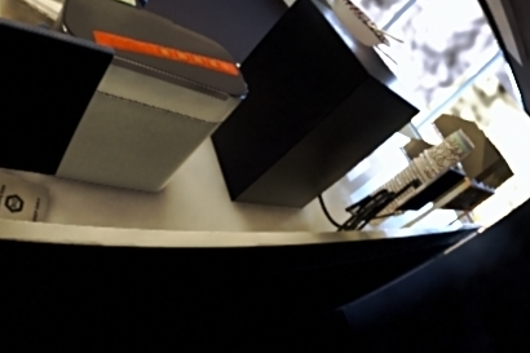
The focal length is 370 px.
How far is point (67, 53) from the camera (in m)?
0.16
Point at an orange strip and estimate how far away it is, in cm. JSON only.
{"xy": [113, 39], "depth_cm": 36.0}
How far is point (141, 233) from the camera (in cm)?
37.8
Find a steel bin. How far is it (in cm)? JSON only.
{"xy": [182, 104], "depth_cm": 42.5}
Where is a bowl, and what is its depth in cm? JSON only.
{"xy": [350, 14], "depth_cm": 57.0}
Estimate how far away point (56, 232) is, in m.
0.32
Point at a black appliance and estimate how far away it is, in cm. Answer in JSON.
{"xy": [297, 117], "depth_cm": 56.6}
